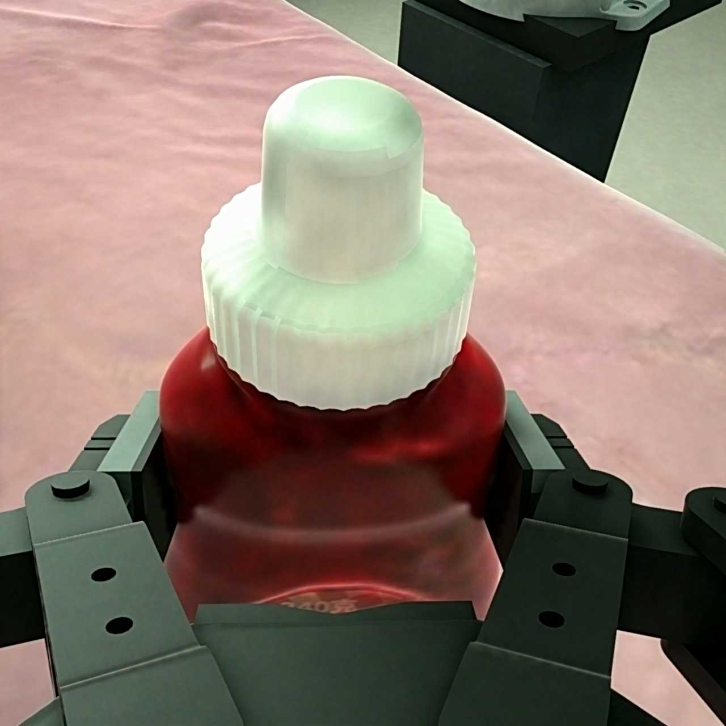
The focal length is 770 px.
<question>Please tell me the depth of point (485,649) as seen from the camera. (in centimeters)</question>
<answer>7</answer>
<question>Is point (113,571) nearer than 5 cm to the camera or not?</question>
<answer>no</answer>
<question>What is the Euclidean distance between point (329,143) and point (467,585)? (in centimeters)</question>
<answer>10</answer>
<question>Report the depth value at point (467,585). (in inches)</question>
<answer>6</answer>
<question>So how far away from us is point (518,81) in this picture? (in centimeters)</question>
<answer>56</answer>
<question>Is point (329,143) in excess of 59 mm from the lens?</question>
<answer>yes</answer>
